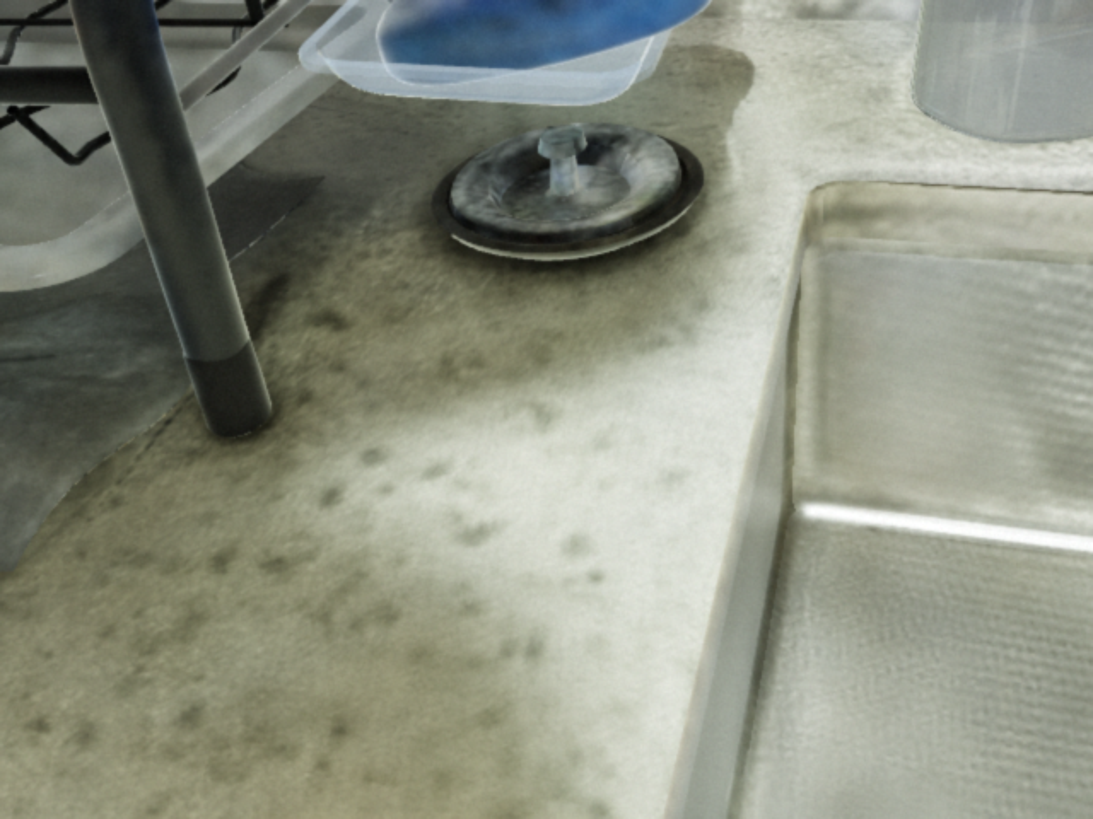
1. The length of the sink stopper is what?
A) 0.155 metres B) 0.081 metres
B
